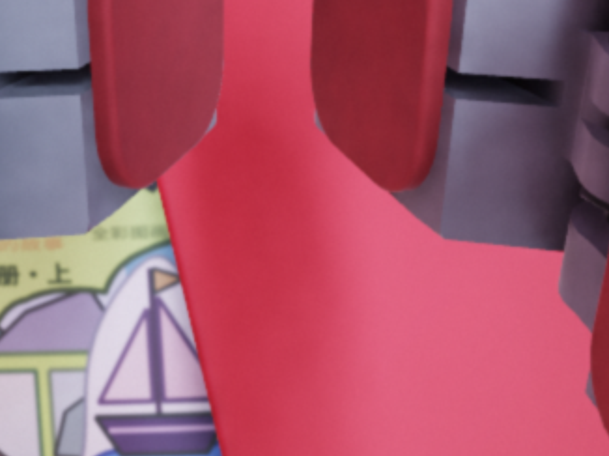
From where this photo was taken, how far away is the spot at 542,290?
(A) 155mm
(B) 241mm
B
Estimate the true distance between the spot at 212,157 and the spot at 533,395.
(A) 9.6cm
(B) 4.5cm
A
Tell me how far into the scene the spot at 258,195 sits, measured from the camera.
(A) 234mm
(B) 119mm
A
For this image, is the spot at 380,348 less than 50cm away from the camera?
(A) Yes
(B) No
A
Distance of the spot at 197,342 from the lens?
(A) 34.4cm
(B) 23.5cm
B
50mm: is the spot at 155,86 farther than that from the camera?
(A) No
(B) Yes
B
